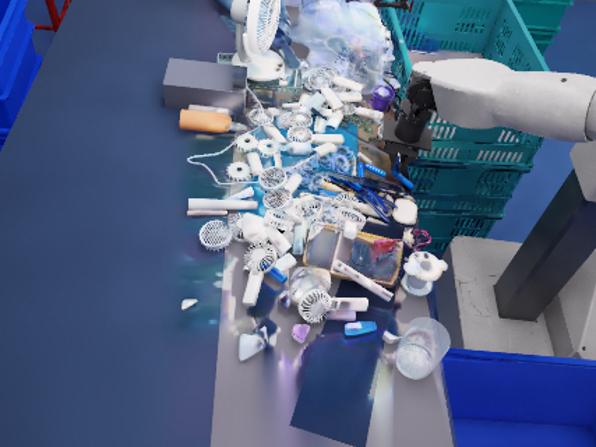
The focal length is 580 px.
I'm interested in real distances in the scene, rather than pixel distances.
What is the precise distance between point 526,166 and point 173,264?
4.108 feet

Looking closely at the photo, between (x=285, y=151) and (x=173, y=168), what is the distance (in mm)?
258

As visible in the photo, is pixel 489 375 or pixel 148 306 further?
pixel 489 375

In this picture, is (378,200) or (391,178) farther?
(391,178)

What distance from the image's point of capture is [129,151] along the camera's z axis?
130.2cm

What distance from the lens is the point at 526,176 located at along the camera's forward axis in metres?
2.55

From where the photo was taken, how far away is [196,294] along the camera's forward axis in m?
1.09

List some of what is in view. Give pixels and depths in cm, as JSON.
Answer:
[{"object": "grey box", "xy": [221, 90], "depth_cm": 136.9}, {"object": "clear container", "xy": [413, 361], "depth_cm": 97.2}, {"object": "white fan component", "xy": [249, 225], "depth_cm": 116.4}]

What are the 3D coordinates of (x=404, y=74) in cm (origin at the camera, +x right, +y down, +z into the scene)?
(31.9, -44.6, 173.1)

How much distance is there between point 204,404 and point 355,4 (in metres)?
1.19

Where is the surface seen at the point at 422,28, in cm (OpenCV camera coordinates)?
(46.3, -72.6, 214.9)

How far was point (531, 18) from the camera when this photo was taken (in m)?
2.72

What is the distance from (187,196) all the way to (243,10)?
48.2 centimetres

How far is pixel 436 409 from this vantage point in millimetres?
993

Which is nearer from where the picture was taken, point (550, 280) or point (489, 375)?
point (489, 375)

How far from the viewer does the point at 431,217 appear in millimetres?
2028

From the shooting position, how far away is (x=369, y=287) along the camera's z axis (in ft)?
3.57

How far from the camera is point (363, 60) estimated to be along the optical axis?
1.53m
